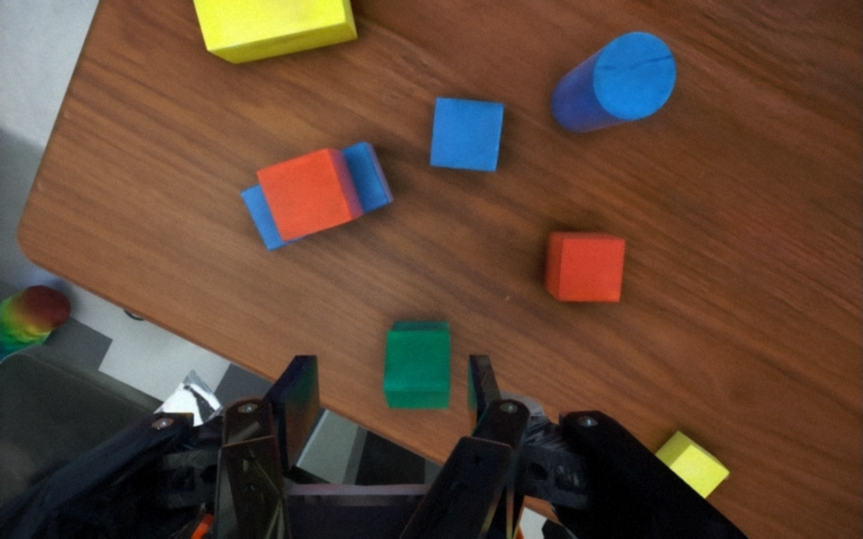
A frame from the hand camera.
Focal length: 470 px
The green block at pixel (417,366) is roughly 1.2 inches across.
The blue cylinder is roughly 1.2 inches across.
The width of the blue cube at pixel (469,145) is 1.1 inches.
